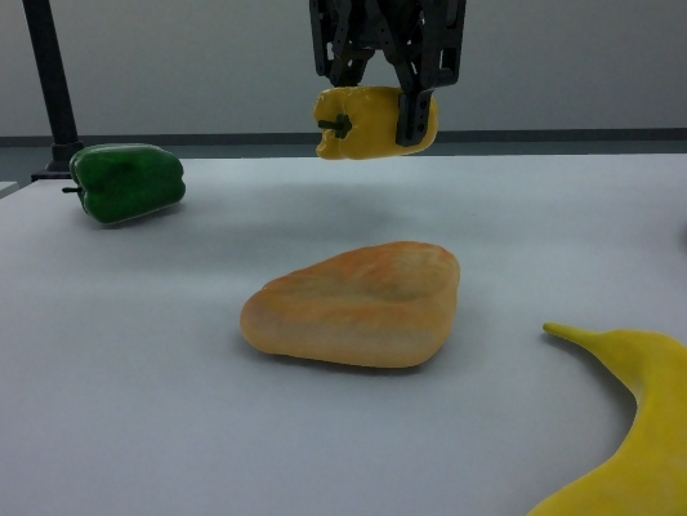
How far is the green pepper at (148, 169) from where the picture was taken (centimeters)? 48.7 cm
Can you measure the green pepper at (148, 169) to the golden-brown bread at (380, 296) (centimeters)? 28.5 cm
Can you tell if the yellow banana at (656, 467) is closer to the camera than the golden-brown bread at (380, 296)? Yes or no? yes
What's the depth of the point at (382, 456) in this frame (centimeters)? 23.5 cm
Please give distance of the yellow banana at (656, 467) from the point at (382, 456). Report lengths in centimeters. 10.0 cm
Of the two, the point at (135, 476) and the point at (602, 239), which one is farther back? the point at (602, 239)
